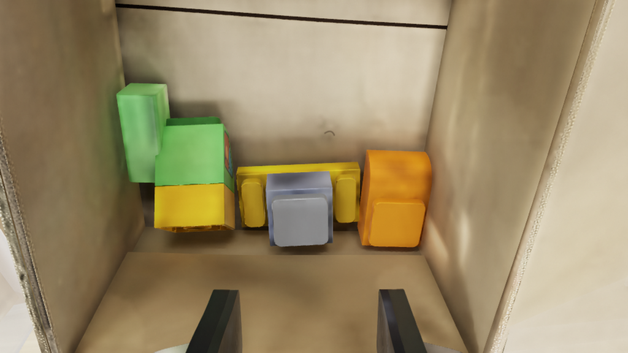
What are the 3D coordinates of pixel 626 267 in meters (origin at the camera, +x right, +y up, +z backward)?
(0.109, -0.032, -0.154)

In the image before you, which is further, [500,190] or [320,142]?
[320,142]

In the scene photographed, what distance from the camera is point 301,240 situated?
8.53 inches

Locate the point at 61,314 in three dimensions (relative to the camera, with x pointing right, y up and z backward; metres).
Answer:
(-0.088, -0.048, -0.154)

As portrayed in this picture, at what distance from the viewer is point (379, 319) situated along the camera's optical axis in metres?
0.131

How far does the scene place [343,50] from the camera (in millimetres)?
213

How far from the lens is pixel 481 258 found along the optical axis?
16.9 centimetres

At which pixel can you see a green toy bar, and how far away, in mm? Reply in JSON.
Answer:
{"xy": [138, 140], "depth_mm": 203}

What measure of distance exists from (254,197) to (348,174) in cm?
4.9

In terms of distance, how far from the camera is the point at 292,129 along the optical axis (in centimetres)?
22.8

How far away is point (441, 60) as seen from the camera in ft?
0.716

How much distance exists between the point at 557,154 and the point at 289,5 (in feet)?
0.432

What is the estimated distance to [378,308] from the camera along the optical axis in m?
0.133

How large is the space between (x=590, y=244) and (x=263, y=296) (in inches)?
4.99

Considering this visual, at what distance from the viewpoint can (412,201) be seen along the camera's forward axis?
0.734 feet

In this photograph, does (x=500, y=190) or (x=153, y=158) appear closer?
(x=500, y=190)

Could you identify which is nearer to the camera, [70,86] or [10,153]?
[10,153]

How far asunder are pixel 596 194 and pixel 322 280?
0.383 ft

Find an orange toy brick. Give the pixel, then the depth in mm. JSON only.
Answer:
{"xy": [389, 189], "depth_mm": 223}
